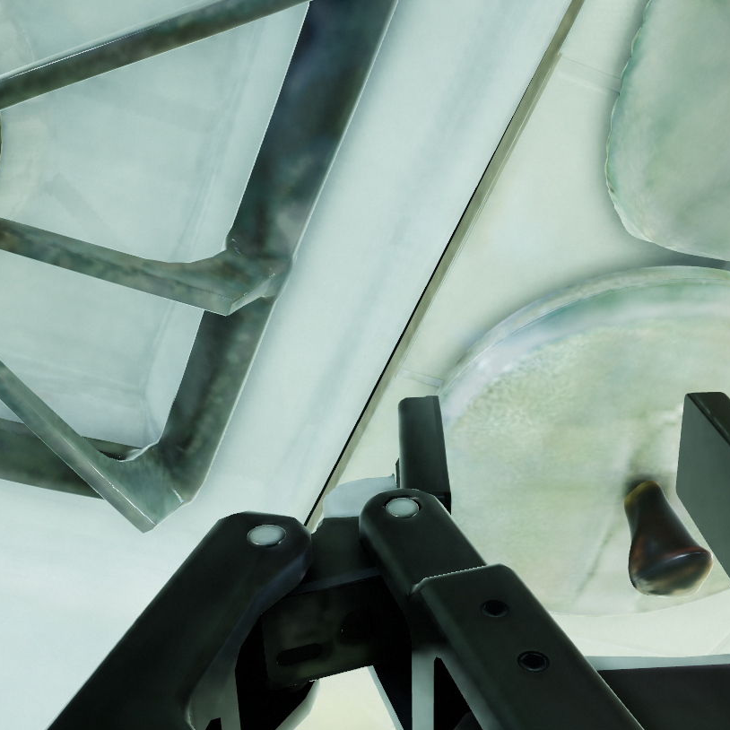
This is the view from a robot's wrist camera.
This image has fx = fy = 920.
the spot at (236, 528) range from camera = 4.8 inches.
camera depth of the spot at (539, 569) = 13.1 inches.
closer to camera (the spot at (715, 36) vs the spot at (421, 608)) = The spot at (421, 608).
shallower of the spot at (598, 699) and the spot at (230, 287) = The spot at (598, 699).
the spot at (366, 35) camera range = 9.3 inches.
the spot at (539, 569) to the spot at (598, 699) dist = 10.1 inches.
